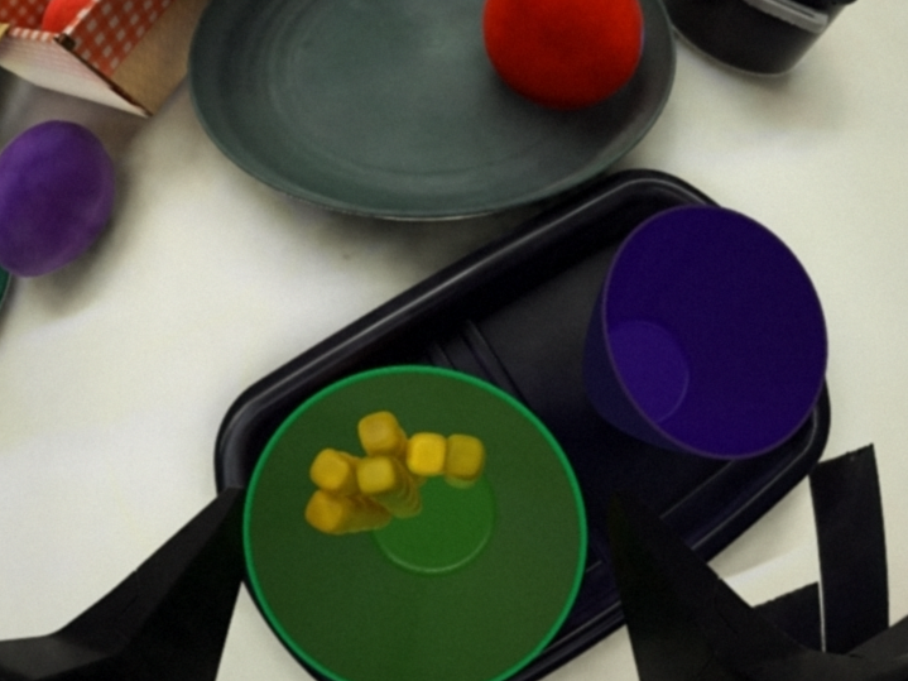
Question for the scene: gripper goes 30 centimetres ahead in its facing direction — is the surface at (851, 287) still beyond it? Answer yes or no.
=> No.
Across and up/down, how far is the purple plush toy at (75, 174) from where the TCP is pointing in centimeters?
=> It needs 17.1 centimetres left and 6.5 centimetres up.
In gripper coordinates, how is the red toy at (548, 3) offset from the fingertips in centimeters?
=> It's 4.4 centimetres right, 12.2 centimetres up and 14.2 centimetres forward.
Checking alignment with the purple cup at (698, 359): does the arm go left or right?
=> The answer is right.
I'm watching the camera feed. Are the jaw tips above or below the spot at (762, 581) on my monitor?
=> In the image, the jaw tips are above the spot at (762, 581).
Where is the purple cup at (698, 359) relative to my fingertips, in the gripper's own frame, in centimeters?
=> In the end effector's frame, the offset from the fingertips to the purple cup at (698, 359) is 11.1 centimetres right, 1.7 centimetres down and 9.6 centimetres forward.
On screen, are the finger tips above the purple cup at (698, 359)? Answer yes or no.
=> No.
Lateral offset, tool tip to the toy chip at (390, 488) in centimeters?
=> Looks like 1.0 centimetres left.
